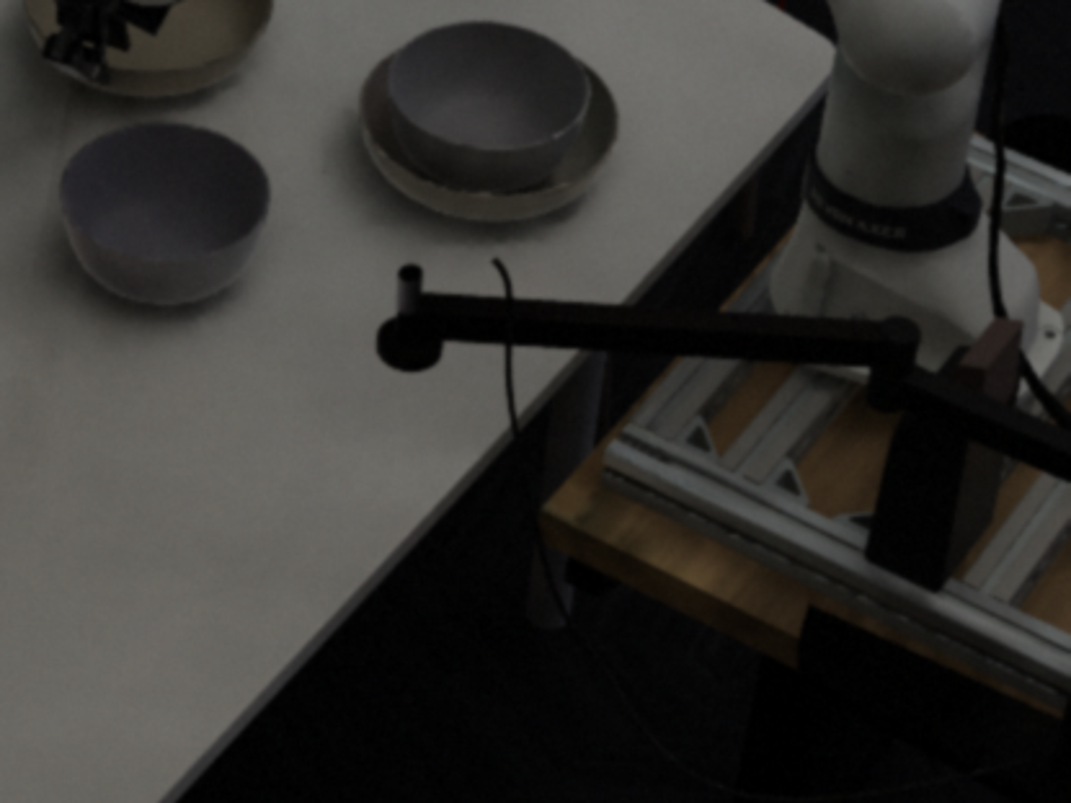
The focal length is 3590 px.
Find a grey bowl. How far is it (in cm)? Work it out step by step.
Location: (458, 107)
Endpoints: (389, 107), (588, 107)
Apparent span = 588 - 389 = 199 px
Physical span ≈ 17.0 cm
Depth = focal length × physical span / apparent span = 3590 × 17.0 / 199 = 306.7 cm
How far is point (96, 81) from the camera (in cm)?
300.7
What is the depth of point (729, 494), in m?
2.639
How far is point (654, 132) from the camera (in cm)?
305.8
